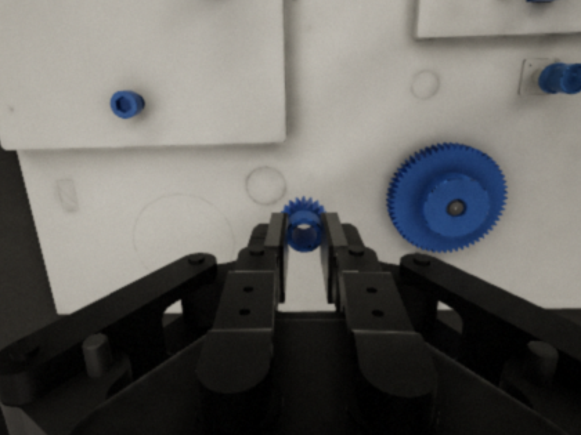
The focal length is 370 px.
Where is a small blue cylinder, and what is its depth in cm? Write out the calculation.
Location: (132, 108)
Edges: (127, 90), (127, 118)
Span in pixels = 118 - 90 = 28 px
True span: about 1.3 cm
Depth = focal length * true span / span in pixels = 370 * 1.3 / 28 = 17.2 cm
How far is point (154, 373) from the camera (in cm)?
7.2
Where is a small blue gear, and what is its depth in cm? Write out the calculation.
Location: (299, 240)
Edges: (301, 200), (312, 250)
Span in pixels = sqrt((312 - 301)^2 + (250 - 200)^2) = 51 px
True span: about 2.3 cm
Depth = focal length * true span / span in pixels = 370 * 2.3 / 51 = 16.7 cm
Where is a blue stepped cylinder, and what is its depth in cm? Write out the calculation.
Location: (556, 72)
Edges: (565, 63), (565, 93)
Span in pixels = 93 - 63 = 30 px
True span: about 1.3 cm
Depth = focal length * true span / span in pixels = 370 * 1.3 / 30 = 16.0 cm
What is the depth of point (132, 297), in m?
0.095
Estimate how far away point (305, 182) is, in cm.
21.3
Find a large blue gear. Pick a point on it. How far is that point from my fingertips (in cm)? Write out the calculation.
Where the fingertips would meet: pixel (304, 240), depth: about 15.6 cm
Large blue gear: pixel (433, 185), depth: about 19.4 cm
Forward = object depth - fingertip depth = 19.4 - 15.6 = 3.8 cm
Right of the fingertips: about 7.0 cm
Down from the fingertips: about -2.4 cm
Total distance = sqrt(forward^2 + right^2 + down^2) = sqrt(3.8^2 + 7.0^2 + (-2.4)^2) = 8.3 cm
